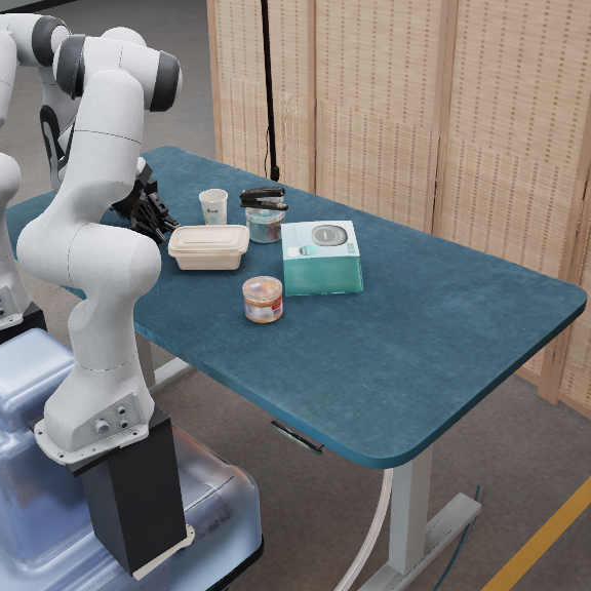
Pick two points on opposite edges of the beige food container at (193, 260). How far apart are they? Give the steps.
True size ≈ 16.3 cm
Edge pixels: (178, 263), (245, 252)
Size in the image = √((245 − 178)² + (263 − 252)²) = 68 px
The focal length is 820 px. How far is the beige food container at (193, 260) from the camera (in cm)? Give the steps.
Depth = focal length × true size ÷ size in the image = 820 × 16.3 ÷ 68 = 196.6 cm
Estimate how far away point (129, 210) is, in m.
1.88
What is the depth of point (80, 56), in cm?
133.5
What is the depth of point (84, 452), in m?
1.41
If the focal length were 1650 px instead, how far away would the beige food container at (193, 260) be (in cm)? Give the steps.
Depth = focal length × true size ÷ size in the image = 1650 × 16.3 ÷ 68 = 395.5 cm
